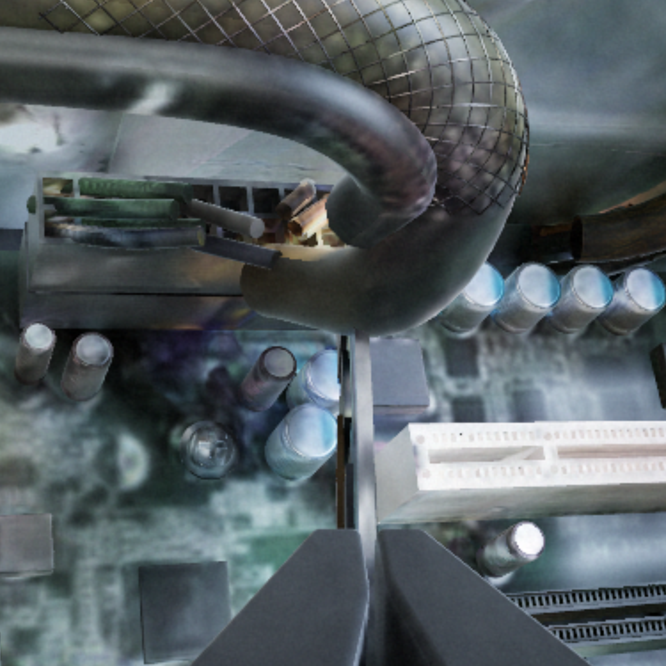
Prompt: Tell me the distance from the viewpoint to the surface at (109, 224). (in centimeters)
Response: roughly 14.6 cm

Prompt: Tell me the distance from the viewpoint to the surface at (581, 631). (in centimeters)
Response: roughly 16.1 cm

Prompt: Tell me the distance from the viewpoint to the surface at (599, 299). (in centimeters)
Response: roughly 18.5 cm

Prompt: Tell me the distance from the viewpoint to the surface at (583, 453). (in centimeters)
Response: roughly 17.0 cm

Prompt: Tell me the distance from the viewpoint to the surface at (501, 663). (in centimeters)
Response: roughly 8.0 cm

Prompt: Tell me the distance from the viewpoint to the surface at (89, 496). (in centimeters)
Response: roughly 16.1 cm

